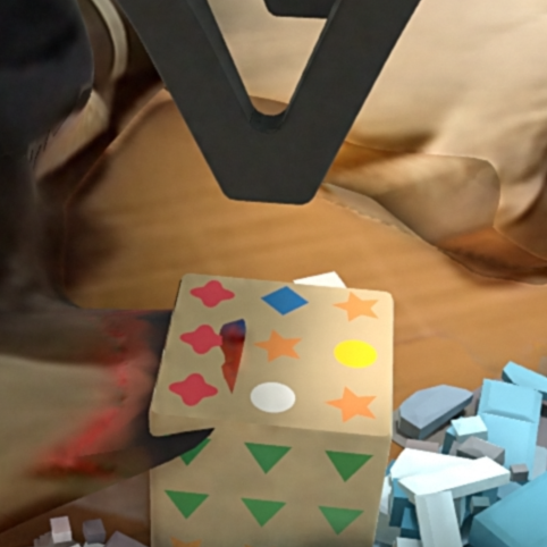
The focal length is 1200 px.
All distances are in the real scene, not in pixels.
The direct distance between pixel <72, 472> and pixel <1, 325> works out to 69 millimetres.
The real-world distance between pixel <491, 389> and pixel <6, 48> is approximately 171 millimetres.
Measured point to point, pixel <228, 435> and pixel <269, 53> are 235 millimetres apart.
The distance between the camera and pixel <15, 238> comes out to 374 millimetres.
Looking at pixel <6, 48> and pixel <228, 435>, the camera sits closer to pixel <228, 435>.
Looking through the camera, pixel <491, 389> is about 352 millimetres away.
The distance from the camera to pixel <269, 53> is 472 millimetres.
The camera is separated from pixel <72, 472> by 281 millimetres.
